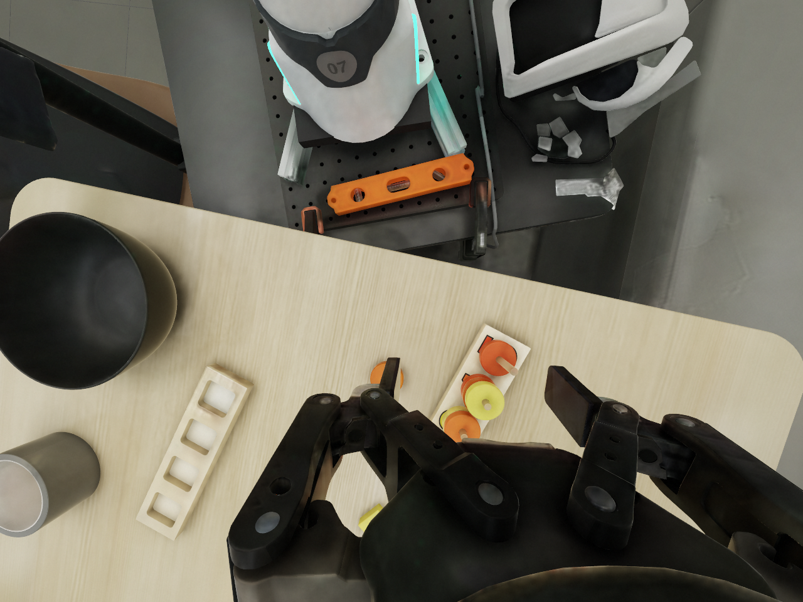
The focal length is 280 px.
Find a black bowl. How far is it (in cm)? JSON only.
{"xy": [108, 319], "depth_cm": 33.4}
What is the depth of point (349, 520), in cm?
33.6
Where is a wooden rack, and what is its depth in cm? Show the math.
Position in the image: (206, 414)
Endpoints: (171, 440), (216, 462)
Span in pixels = sqrt((216 - 171)^2 + (462 - 440)^2) = 50 px
True span: about 5.6 cm
Distance = focal length * true span / span in pixels = 280 * 5.6 / 50 = 31.4 cm
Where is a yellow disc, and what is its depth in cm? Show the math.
Position in the image: (477, 390)
Endpoints: (465, 400), (504, 400)
Span in pixels = 504 - 465 = 39 px
True span: about 3.7 cm
Distance = focal length * true span / span in pixels = 280 * 3.7 / 39 = 26.6 cm
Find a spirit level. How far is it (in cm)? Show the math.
Position in the image: (450, 167)
Endpoints: (328, 203), (473, 166)
Span in pixels = sqrt((473 - 328)^2 + (203 - 166)^2) = 150 px
True span: about 20.0 cm
Distance = focal length * true span / span in pixels = 280 * 20.0 / 150 = 37.3 cm
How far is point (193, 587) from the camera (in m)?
0.356
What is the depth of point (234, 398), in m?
0.319
